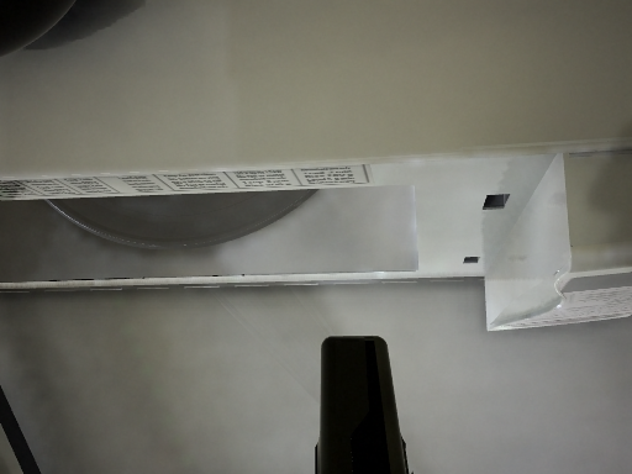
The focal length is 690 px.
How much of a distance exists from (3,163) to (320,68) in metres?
0.114

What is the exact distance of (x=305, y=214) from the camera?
0.485 metres

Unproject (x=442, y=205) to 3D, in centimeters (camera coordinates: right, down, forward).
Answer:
(5.2, -1.3, 28.5)

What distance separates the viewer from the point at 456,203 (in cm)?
28.1

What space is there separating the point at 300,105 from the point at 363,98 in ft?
0.068

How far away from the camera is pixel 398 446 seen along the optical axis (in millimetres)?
95

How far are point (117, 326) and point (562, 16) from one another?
1.397 ft

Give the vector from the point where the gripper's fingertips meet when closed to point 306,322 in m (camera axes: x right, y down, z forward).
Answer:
(-0.013, 0.041, 0.403)

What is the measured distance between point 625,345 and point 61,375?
0.423m

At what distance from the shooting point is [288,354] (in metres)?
0.521

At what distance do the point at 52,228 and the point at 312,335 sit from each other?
0.686ft

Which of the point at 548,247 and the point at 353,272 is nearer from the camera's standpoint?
the point at 548,247

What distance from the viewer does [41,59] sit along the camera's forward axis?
0.804 ft

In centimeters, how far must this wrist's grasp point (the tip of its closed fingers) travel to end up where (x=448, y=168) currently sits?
12.8

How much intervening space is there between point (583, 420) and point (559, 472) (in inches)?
1.54

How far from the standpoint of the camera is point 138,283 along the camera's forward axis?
522 millimetres

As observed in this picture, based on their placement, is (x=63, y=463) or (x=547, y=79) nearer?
(x=547, y=79)

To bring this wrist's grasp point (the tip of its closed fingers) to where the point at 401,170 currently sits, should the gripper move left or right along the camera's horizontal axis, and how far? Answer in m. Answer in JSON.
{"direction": "right", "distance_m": 0.023}

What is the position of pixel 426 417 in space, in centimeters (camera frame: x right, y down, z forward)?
(7.9, 13.0, 49.6)

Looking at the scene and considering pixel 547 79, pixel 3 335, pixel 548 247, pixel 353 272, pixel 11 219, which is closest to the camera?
pixel 547 79

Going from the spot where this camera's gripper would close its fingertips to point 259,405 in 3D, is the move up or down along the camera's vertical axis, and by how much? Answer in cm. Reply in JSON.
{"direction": "down", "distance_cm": 10.2}

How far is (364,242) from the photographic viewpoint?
18.69 inches

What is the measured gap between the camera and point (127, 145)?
23.3 centimetres

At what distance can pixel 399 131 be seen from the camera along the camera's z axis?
220 mm

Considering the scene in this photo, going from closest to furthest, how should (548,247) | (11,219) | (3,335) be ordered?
(548,247) → (11,219) → (3,335)

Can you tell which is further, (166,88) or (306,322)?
(306,322)

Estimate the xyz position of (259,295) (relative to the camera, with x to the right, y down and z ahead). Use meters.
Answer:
(-0.043, 0.045, 0.533)
